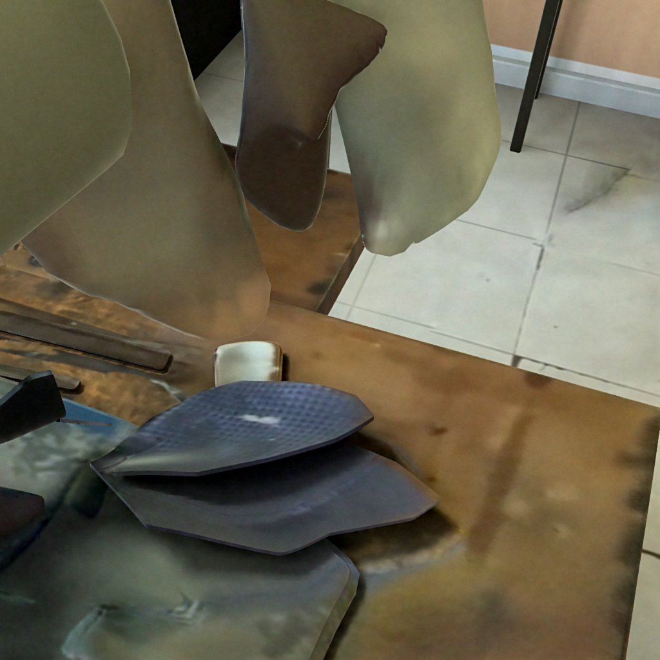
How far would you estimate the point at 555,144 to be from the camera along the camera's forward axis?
6.110ft

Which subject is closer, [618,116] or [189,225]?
[189,225]

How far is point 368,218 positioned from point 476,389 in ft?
0.450

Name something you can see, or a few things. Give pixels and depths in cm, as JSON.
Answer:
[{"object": "grey blue cloth", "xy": [282, 454], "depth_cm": 24.7}, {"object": "black angular block", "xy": [28, 412], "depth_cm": 22.7}, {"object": "dark brown strip", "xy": [82, 338], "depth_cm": 31.1}]

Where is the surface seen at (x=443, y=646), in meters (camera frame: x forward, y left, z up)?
(0.237, -0.032, -0.090)

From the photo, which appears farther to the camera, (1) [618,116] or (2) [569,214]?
(1) [618,116]

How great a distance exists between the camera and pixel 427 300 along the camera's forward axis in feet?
5.012

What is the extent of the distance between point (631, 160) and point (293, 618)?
70.71 inches

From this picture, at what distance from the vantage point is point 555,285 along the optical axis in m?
1.565

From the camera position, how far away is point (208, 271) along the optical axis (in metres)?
0.181

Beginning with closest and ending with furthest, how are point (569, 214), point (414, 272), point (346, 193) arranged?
point (346, 193)
point (414, 272)
point (569, 214)

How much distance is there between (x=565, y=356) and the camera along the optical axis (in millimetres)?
1450

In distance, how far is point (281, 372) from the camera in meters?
0.305

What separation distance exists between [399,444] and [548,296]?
1.323 m

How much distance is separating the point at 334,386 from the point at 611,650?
0.406ft

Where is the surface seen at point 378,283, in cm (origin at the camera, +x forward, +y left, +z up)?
(155.1, -9.0, 8.6)

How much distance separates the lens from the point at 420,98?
0.167 m

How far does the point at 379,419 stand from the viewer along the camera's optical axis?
29.1 centimetres
